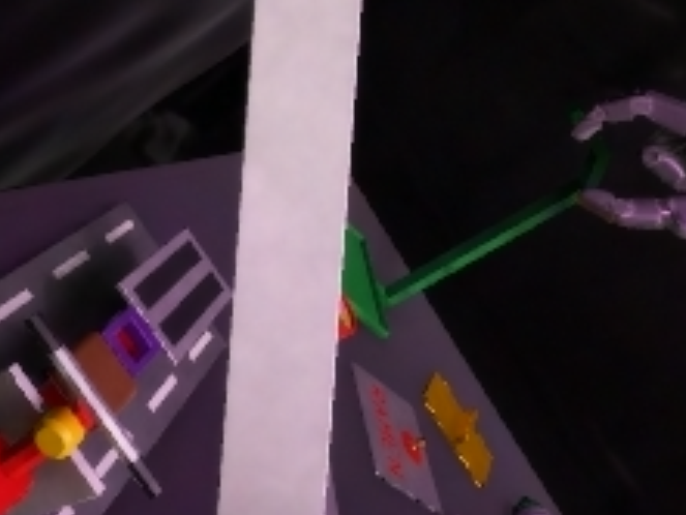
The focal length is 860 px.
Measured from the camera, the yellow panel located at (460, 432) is 842mm away.
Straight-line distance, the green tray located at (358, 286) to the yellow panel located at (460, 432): 166mm.
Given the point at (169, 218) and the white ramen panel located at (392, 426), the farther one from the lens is the white ramen panel located at (392, 426).
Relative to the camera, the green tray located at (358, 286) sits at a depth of 836mm.
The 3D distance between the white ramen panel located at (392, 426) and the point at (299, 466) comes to 612mm.
